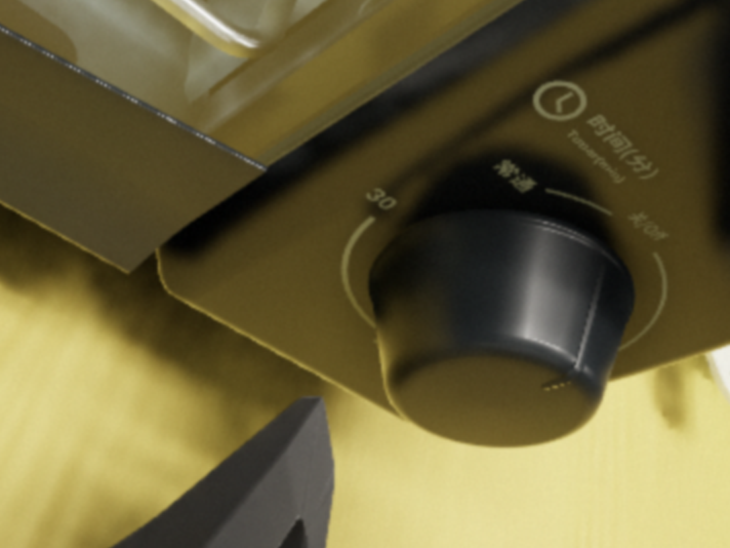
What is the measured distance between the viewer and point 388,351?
11.2 centimetres

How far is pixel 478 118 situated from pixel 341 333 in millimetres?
52

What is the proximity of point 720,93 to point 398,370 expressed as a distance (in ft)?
0.167

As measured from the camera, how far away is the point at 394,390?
4.46 inches

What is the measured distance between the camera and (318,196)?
0.372ft

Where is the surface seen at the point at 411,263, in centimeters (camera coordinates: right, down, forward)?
(0.6, -0.1, 11.1)

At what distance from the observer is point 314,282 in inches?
5.01

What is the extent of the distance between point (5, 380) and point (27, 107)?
5.0 centimetres

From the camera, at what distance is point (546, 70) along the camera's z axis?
8.9 centimetres

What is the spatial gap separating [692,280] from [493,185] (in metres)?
0.032

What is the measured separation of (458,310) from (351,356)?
4.1cm

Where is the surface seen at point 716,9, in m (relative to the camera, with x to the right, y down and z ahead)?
(0.034, -0.025, 0.077)

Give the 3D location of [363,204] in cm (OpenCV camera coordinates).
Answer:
(0.0, -0.9, 11.1)

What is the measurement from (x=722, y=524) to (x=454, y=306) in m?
0.215

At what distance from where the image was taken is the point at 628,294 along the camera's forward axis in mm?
114

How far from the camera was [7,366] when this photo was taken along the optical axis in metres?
0.146

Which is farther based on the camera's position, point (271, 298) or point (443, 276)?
point (271, 298)

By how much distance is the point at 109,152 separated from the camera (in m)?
0.115

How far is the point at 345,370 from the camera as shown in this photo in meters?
0.147
